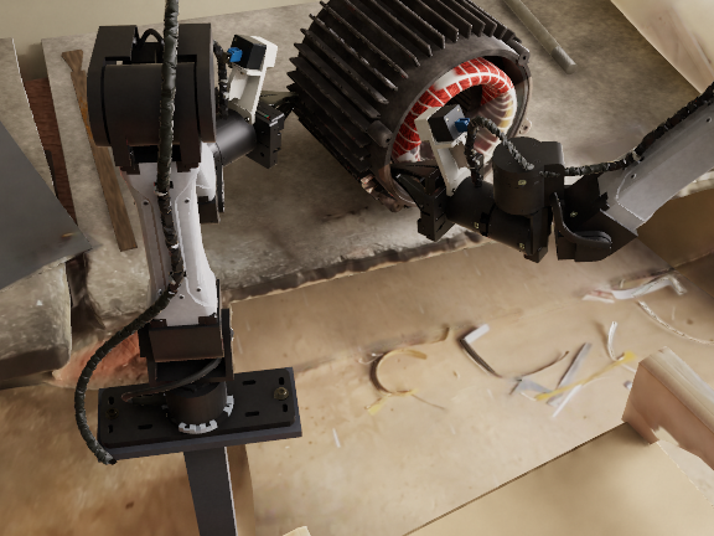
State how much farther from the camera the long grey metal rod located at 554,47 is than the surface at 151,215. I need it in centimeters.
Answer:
The range offset of the long grey metal rod located at 554,47 beyond the surface at 151,215 is 66.1cm.
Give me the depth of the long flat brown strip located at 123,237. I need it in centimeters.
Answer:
The camera's distance to the long flat brown strip located at 123,237 comes out to 111.3cm.
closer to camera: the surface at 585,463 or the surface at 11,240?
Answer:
The nearer to the camera, of the surface at 585,463 and the surface at 11,240, is the surface at 11,240.
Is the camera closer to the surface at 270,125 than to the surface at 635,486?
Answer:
yep
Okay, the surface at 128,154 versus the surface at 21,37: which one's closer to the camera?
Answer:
Of the surface at 128,154 and the surface at 21,37, the lower depth value goes to the surface at 128,154.
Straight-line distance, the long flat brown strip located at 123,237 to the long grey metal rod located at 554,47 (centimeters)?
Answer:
A string stretched from the long flat brown strip located at 123,237 to the long grey metal rod located at 554,47 would measure 73.6cm.
